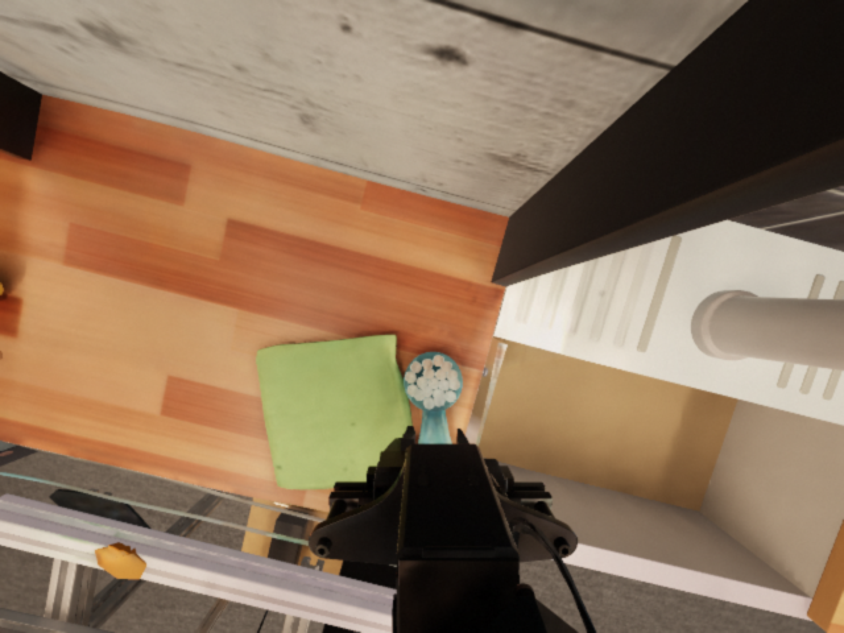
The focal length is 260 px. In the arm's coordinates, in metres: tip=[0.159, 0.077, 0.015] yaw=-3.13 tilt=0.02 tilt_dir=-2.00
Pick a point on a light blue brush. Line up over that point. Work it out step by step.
Light blue brush: pixel (430, 371)
Going straight down, the gripper lands at: (432, 427)
Gap right in the picture ≈ -0.002 m
Gap up in the picture ≈ 0.044 m
Picture right, in the arm's axes = (cos(yaw), sin(yaw)) = (cos(-3.13), sin(-3.13)) = (-1.000, -0.012)
Picture up, in the arm's axes = (-sin(yaw), cos(yaw)) = (0.012, -1.000)
Move = gap right × picture right + gap up × picture up = -0.002 × (-1.000, -0.012) + 0.044 × (0.012, -1.000) = (0.003, -0.044) m
New position = tip + move = (0.159, 0.077) + (0.003, -0.044) = (0.162, 0.033) m
Distance to move = √(0.003² + (-0.044)²) = 0.044 m
Lined up to begin with (within 0.02 m)? 0.044 ≥ 0.02, so no
